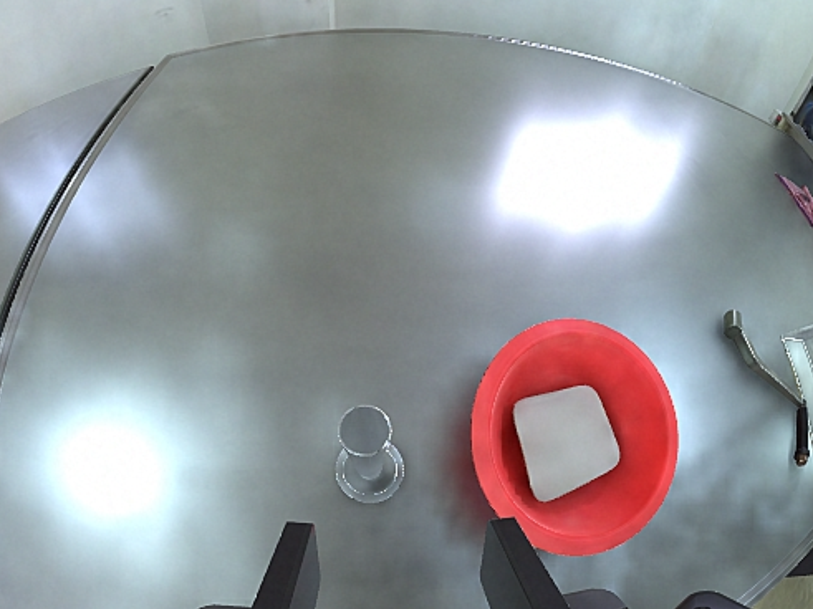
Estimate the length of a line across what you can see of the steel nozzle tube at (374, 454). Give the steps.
Physical size: about 4.4 cm
Endpoints: (339, 454), (399, 454)
Apparent size = 399 - 339 = 60 px
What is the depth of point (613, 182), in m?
0.44
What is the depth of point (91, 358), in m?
0.29
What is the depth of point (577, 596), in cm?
4.6
